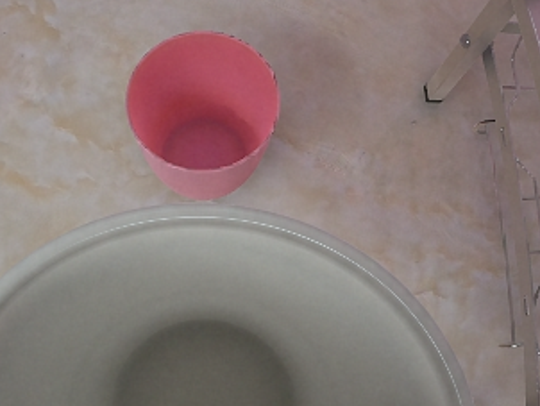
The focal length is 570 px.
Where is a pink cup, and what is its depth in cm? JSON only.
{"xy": [204, 83], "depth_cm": 34.9}
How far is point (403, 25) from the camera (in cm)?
41.1
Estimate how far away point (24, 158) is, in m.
0.38
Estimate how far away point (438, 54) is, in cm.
40.5
